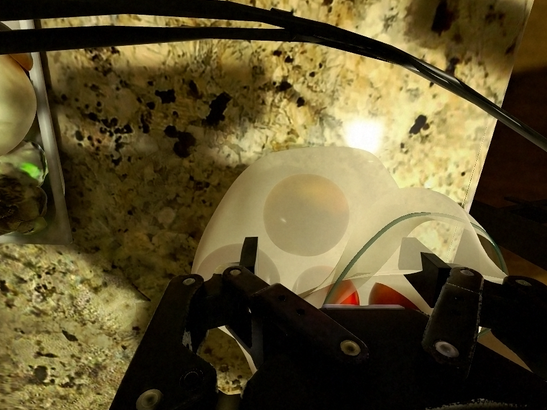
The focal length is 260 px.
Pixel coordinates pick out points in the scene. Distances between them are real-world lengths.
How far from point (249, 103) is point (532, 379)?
0.213m

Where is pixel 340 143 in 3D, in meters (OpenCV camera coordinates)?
(0.059, -0.054, 0.223)

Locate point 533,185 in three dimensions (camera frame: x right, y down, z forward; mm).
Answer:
(1199, -92, 1180)

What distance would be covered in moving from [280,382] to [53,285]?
29.8 centimetres

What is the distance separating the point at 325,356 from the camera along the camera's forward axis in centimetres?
6.9

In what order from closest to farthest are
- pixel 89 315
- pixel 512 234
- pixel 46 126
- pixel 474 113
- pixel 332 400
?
pixel 332 400 < pixel 46 126 < pixel 474 113 < pixel 89 315 < pixel 512 234

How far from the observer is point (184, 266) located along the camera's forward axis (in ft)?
0.846

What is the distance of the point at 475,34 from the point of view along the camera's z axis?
19.9cm

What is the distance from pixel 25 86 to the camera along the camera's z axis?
16.8 cm

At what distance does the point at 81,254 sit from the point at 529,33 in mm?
1575

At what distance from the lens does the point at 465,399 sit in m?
0.063

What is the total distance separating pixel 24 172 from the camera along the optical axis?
0.644 feet

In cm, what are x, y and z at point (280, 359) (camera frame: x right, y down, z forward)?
(0.2, 4.3, 7.4)

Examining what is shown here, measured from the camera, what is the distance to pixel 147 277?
0.261 metres

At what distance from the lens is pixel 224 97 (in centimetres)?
21.1

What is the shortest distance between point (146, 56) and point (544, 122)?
1566 millimetres

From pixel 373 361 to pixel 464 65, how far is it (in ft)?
0.791

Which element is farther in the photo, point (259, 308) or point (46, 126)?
point (46, 126)

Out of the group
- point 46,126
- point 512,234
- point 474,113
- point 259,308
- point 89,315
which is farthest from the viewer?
point 512,234

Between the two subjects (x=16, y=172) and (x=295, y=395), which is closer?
(x=295, y=395)

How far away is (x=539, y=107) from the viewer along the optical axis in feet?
3.535

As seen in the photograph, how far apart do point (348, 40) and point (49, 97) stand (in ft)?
0.797
